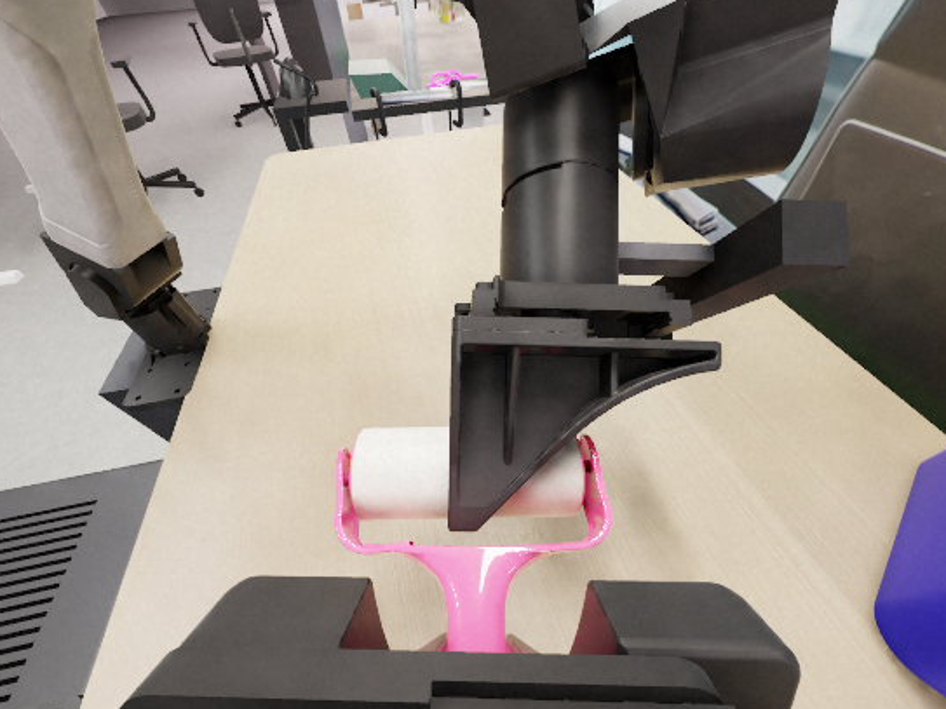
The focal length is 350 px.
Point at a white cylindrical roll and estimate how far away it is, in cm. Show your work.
Location: (380, 462)
Endpoints: (399, 428), (399, 518)
Size in the image = 518 - 428 = 90 px
Physical size ≈ 4.0 cm
Distance from the camera = focal length * physical size / size in the image = 350 * 4.0 / 90 = 15.6 cm
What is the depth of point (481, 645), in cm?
11.4
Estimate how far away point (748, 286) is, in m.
0.154
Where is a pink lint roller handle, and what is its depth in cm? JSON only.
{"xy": [478, 591], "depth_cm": 12.2}
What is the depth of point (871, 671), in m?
0.213
